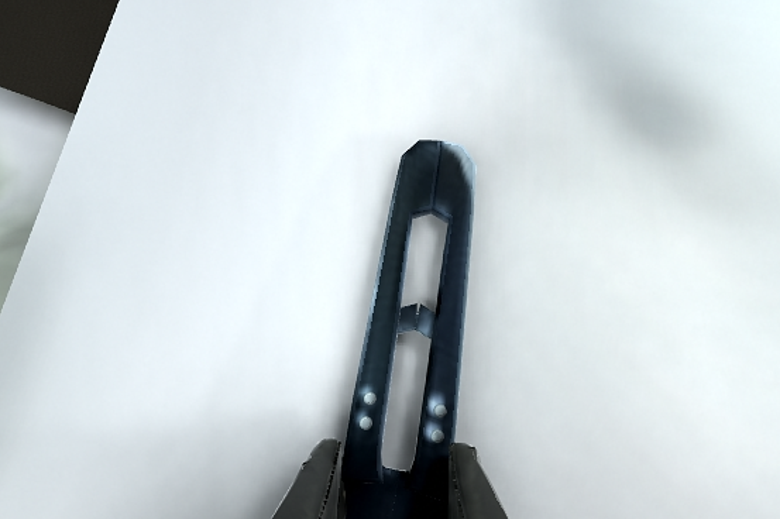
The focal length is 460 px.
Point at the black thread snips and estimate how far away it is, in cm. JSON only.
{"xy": [439, 188], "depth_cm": 11.9}
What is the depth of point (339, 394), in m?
0.108
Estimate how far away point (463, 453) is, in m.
0.088
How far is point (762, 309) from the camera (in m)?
0.112
